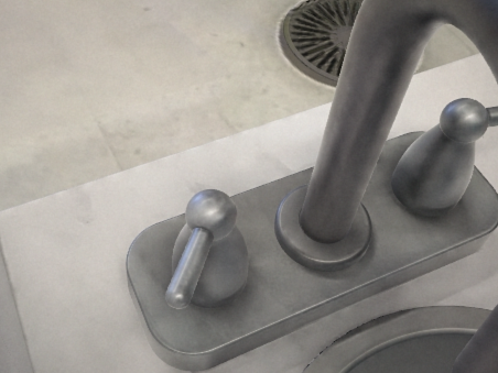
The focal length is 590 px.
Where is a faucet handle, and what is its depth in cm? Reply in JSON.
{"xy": [212, 278], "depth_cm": 19.9}
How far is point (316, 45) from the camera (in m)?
0.968
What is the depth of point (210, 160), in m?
0.274
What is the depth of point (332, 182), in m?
0.194
